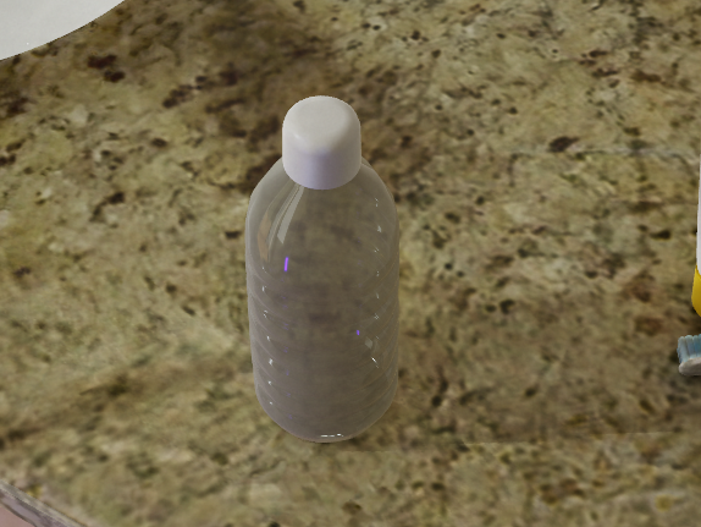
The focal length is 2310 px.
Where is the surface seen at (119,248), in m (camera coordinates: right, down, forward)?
(-0.100, -0.006, 1.002)

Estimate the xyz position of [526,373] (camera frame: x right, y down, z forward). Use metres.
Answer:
(0.073, 0.046, 0.959)

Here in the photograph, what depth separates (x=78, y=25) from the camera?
4.232ft

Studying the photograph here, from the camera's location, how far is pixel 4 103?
3.468ft

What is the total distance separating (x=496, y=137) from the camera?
1.043 m

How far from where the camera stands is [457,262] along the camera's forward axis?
99.7 centimetres

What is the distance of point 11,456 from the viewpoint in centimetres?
93.4

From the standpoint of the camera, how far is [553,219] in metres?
1.012

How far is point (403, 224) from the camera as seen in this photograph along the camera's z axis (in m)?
1.011

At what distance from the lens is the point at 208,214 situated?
39.94 inches
